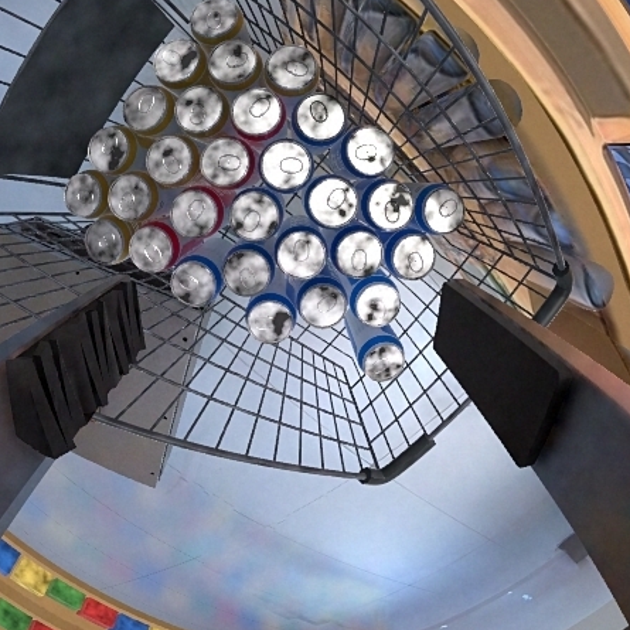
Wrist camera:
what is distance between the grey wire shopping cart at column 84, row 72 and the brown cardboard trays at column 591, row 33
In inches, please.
~18 inches.
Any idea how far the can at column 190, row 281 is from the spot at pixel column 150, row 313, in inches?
~10 inches.
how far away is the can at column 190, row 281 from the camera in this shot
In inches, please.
~15 inches.
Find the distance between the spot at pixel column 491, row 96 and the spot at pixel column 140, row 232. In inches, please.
~15 inches.
